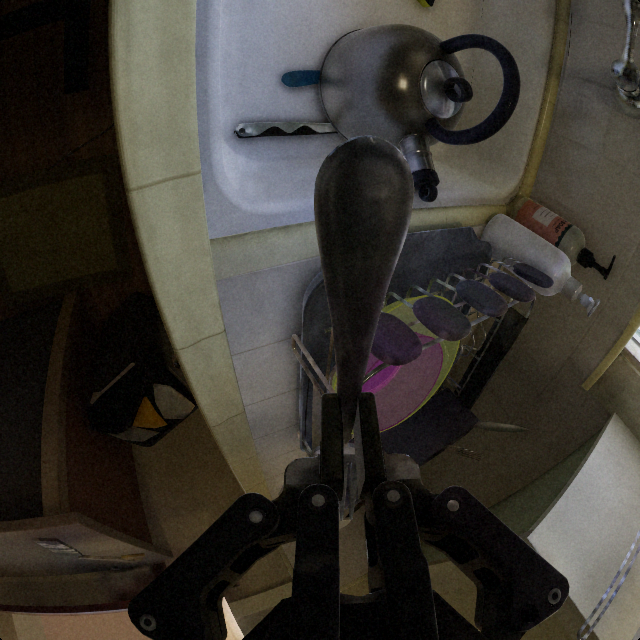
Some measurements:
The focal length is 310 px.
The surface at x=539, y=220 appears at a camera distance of 14.5 in.
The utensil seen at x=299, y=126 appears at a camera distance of 14.0 in.
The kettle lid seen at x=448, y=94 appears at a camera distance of 10.4 in.
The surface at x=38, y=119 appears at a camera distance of 21.5 in.
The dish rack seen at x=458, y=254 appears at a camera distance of 15.0 in.
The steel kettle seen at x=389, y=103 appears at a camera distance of 11.0 in.
